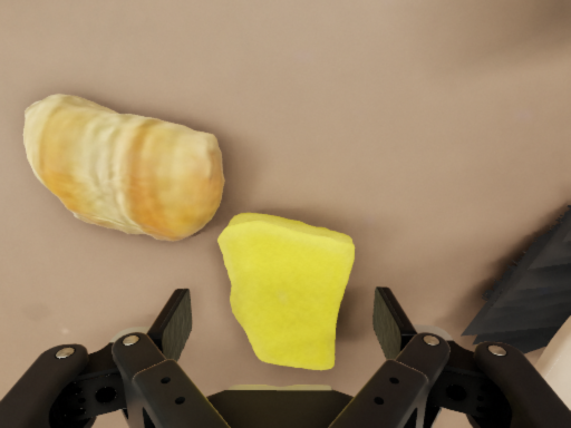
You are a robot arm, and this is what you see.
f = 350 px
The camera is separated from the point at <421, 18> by 0.150 m.
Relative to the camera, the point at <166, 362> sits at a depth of 0.099 m.
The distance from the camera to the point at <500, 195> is 0.171 m.
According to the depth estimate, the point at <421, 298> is 0.188 m from the camera.
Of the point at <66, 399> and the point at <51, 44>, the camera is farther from the point at <51, 44>.
